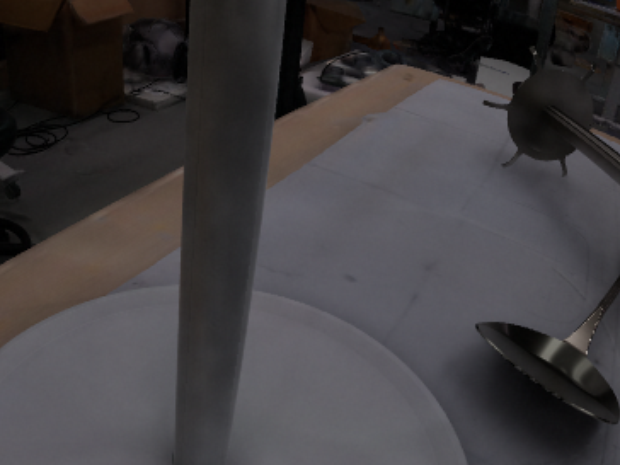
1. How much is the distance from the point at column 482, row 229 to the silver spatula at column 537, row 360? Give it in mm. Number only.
135
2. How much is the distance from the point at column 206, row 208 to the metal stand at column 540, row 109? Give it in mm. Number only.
429
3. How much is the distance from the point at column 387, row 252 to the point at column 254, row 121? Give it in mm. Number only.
243
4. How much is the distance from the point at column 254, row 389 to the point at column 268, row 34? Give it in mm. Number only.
155
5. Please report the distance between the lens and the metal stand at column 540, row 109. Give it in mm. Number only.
462
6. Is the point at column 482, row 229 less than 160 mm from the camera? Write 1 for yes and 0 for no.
0
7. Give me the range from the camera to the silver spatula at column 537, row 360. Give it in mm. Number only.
271
